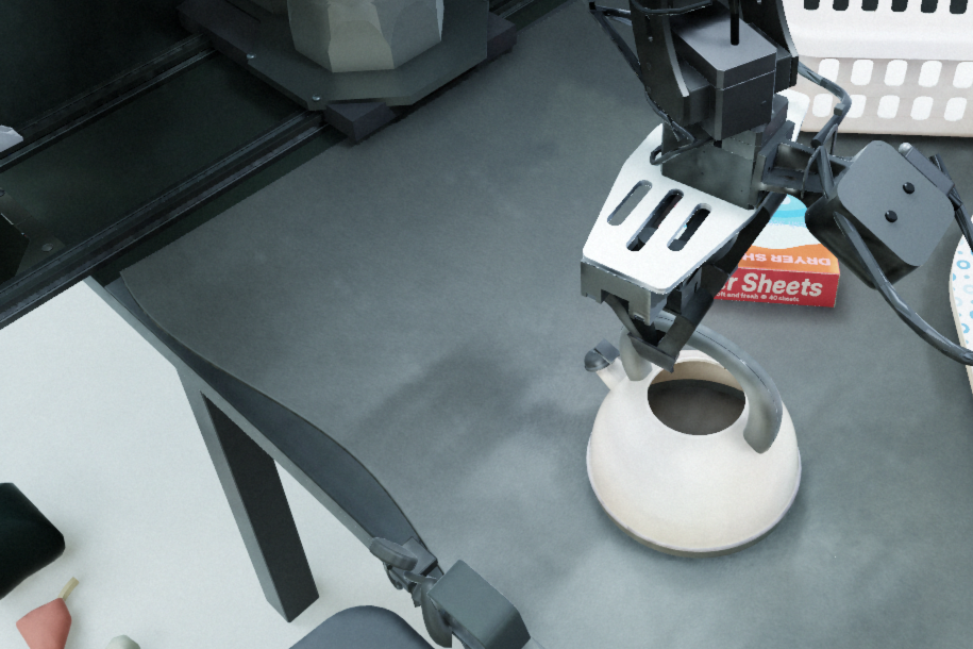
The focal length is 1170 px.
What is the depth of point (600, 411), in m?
0.692
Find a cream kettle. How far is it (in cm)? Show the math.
Location: (658, 467)
Edge pixels: (588, 444), (796, 438)
Size in the image = √((796 − 588)² + (444 − 438)²) = 208 px
Physical size ≈ 11.9 cm
Depth = focal length × physical size / size in the image = 1170 × 11.9 / 208 = 66.9 cm
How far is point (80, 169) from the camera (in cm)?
95.5
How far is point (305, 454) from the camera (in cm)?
73.0
